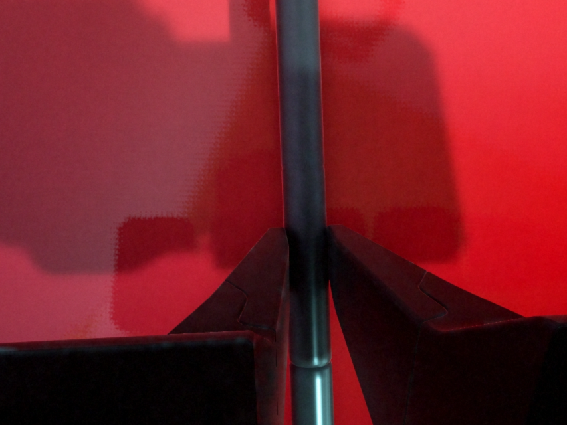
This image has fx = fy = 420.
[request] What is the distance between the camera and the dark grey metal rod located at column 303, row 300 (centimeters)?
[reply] ~10.4 centimeters
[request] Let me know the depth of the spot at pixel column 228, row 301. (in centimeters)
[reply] ~6.7 centimeters
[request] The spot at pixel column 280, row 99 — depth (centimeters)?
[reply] ~10.6 centimeters
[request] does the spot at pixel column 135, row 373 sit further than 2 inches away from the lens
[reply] no
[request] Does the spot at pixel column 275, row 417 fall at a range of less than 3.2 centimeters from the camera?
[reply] no
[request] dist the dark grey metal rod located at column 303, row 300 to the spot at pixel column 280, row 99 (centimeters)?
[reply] ~5.0 centimeters
